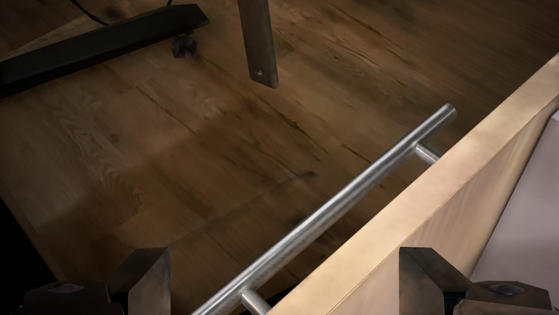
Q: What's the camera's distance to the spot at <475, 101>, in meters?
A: 1.24
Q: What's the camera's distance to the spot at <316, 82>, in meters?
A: 1.29
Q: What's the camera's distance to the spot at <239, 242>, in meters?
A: 1.03
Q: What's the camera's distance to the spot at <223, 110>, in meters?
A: 1.24
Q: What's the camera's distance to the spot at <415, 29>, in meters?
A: 1.40
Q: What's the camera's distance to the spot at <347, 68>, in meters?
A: 1.32
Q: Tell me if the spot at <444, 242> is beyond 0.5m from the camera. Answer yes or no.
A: No.
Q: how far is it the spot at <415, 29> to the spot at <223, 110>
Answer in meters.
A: 0.52
